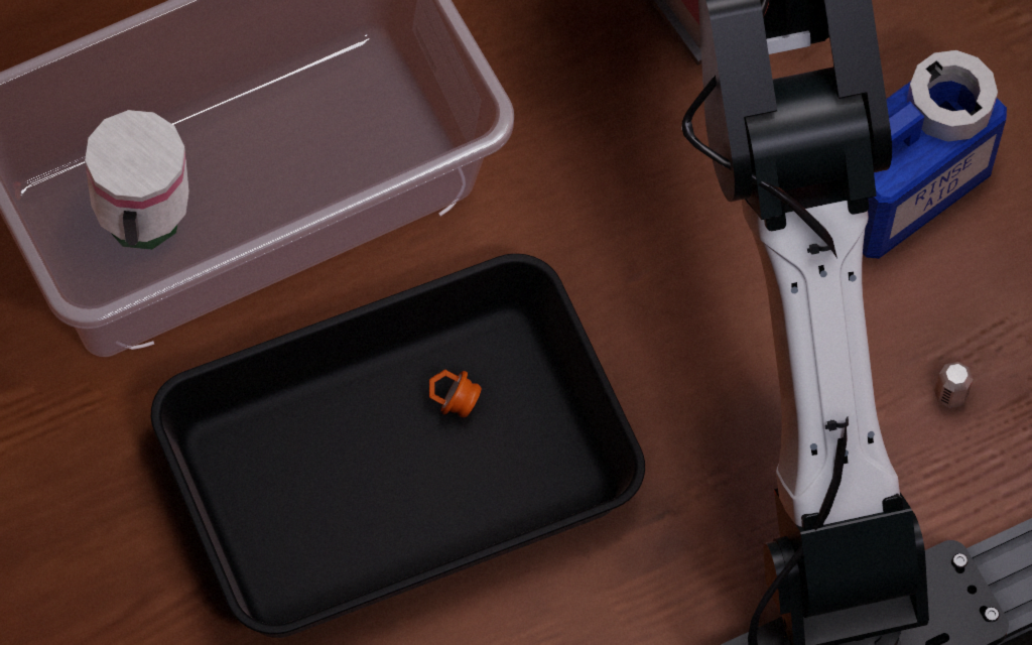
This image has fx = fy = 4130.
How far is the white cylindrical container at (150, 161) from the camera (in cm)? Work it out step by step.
Real size: about 8.5 cm
Edge pixels: (128, 109), (146, 241)
Apparent size = sqrt((146 - 128)^2 + (241 - 109)^2) = 133 px
Distance from the camera = focal length * real size / apparent size = 4130 * 8.5 / 133 = 263.9 cm
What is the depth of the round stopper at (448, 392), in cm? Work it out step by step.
Real size: about 3.2 cm
Edge pixels: (429, 392), (479, 394)
Apparent size = sqrt((479 - 429)^2 + (394 - 392)^2) = 50 px
Distance from the camera = focal length * real size / apparent size = 4130 * 3.2 / 50 = 264.3 cm
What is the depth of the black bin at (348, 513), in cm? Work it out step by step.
Real size: about 27.0 cm
Edge pixels: (191, 520), (601, 364)
Apparent size = sqrt((601 - 191)^2 + (520 - 364)^2) = 439 px
Distance from the camera = focal length * real size / apparent size = 4130 * 27.0 / 439 = 254.0 cm
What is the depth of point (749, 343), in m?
2.605
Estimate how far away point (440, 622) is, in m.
2.517
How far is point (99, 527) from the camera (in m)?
2.538
